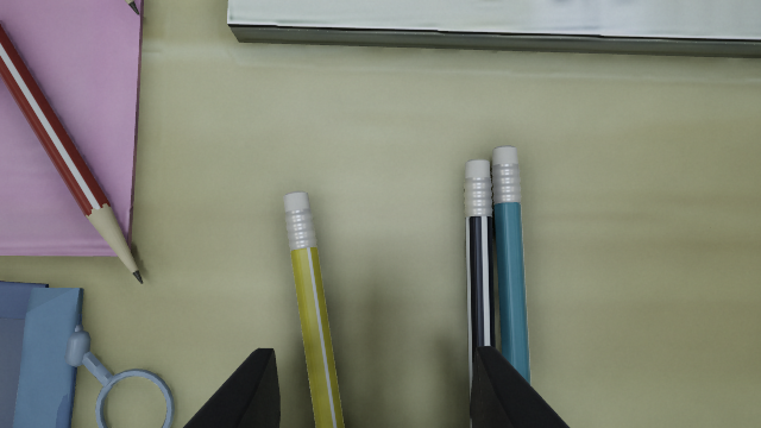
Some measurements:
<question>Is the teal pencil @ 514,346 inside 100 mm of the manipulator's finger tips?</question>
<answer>Yes.</answer>
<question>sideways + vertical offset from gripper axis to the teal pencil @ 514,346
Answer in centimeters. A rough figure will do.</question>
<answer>Right: 4 cm, then down: 3 cm.</answer>
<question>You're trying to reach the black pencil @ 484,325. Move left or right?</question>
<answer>Right.</answer>
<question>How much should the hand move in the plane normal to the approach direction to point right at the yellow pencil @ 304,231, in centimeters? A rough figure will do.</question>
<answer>Left: 2 cm, then down: 1 cm.</answer>
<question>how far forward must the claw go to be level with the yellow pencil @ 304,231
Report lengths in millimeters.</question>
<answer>62 mm.</answer>
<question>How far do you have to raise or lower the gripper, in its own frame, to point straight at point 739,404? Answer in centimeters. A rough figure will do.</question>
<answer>Down: 5 cm.</answer>
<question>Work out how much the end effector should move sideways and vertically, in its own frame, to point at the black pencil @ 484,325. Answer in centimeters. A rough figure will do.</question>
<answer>Right: 3 cm, then down: 3 cm.</answer>
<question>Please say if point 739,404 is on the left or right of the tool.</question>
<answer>Right.</answer>
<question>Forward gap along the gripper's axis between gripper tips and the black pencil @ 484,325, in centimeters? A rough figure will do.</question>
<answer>5 cm.</answer>
